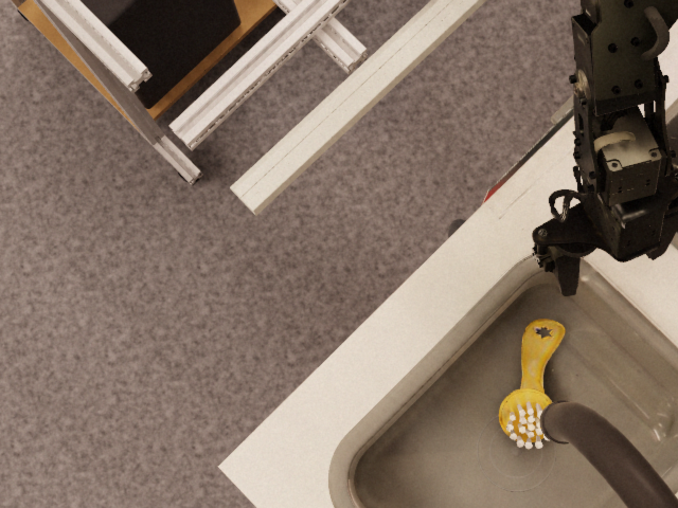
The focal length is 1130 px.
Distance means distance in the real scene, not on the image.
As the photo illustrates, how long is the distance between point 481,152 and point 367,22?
23.0 cm

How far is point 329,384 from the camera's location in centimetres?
77.9

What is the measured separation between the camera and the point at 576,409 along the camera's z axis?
2.070 feet

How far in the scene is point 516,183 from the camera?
79.6 centimetres

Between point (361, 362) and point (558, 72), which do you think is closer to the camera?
point (361, 362)

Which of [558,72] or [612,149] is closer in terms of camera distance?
[612,149]

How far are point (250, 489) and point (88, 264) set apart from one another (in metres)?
0.744

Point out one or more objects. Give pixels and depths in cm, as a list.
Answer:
- yellow brush (531,403): 81.9 cm

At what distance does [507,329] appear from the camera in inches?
33.27

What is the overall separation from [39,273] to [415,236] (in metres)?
0.482

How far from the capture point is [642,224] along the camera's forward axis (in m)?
0.630

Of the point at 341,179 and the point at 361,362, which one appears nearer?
the point at 361,362

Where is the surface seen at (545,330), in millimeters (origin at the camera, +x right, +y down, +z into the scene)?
(154, 57, 844)

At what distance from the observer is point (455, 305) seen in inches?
30.88

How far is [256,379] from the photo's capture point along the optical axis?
142.1 cm

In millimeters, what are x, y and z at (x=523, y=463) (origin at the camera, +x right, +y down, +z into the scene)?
(136, 154, 829)

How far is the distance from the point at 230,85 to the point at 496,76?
718 millimetres

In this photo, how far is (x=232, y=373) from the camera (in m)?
1.423
